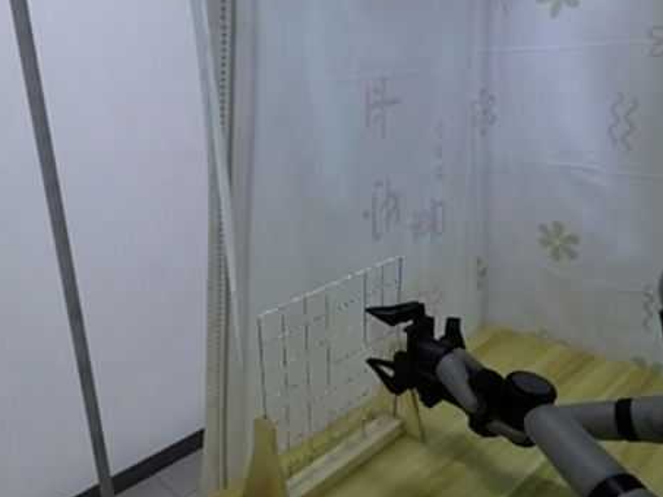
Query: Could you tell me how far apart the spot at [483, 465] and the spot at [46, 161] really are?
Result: Just about 92.7 cm.
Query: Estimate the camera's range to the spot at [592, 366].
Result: About 147.1 cm.
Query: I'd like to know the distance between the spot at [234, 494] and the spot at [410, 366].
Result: It comes to 42.0 cm.
